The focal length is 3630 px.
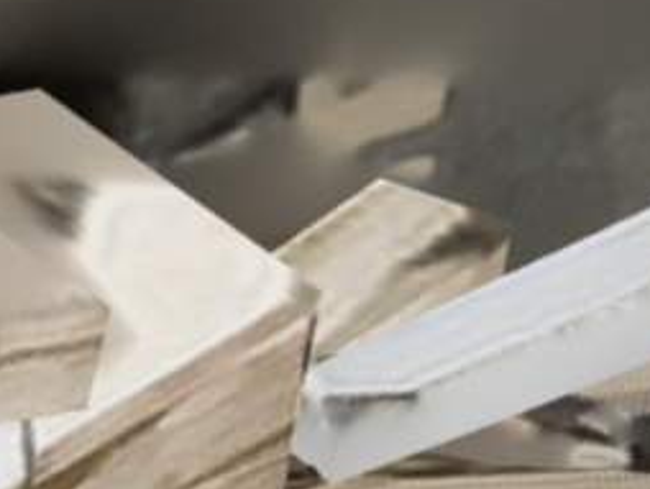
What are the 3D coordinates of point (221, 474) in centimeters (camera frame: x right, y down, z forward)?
(-3.7, 8.2, 128.8)

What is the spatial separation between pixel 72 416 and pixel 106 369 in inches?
0.74

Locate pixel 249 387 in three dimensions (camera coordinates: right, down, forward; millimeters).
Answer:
(-26, 50, 1273)

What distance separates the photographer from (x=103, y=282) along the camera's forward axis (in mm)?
1234

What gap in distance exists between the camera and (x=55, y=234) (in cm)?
125.4

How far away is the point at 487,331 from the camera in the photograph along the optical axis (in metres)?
1.468

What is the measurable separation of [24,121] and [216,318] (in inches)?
5.30

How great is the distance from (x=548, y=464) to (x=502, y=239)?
12.1 cm

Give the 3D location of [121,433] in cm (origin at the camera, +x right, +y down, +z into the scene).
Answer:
(-6.9, 6.4, 122.8)

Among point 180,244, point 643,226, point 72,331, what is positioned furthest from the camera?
point 643,226

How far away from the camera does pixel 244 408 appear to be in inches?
50.28

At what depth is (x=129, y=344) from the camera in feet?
3.950

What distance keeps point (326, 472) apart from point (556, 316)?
119 millimetres

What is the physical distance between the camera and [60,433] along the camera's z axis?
120.1 cm

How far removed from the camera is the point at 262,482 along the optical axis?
4.304ft

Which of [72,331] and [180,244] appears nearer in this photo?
[72,331]

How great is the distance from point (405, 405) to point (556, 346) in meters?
0.076

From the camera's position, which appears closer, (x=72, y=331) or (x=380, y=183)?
(x=72, y=331)

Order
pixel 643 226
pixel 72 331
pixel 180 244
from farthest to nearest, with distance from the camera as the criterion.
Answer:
pixel 643 226 → pixel 180 244 → pixel 72 331

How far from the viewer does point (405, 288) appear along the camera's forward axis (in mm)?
1549

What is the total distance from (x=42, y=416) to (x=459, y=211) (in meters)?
0.474

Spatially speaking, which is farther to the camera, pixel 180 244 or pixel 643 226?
pixel 643 226

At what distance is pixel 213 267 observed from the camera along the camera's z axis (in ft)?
4.159
